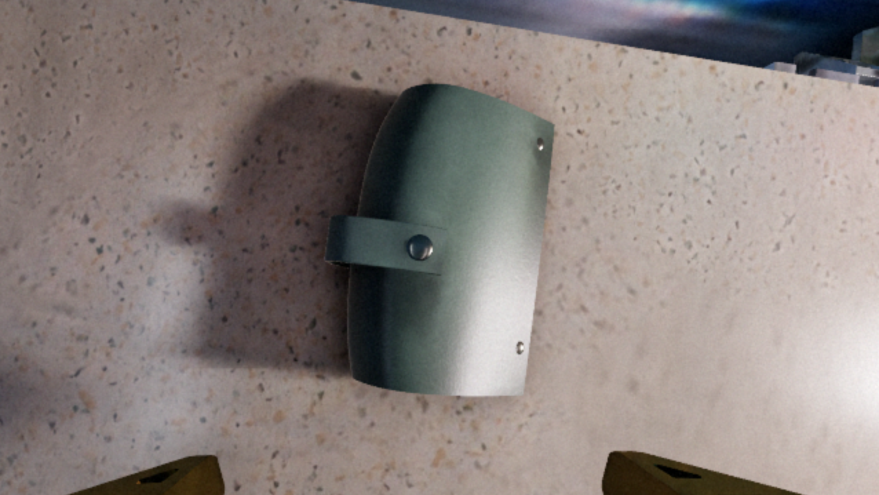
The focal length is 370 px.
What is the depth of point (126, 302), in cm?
13.7
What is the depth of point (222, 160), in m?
0.139
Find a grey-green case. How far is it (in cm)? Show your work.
Location: (477, 239)
Opposite edges: (415, 392), (453, 85)
Span in the image = sqrt((453 - 415)^2 + (392 - 85)^2) = 309 px
Actual span ≈ 10.1 cm
Depth = focal length * actual span / span in the image = 370 * 10.1 / 309 = 12.1 cm
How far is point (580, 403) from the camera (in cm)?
14.1
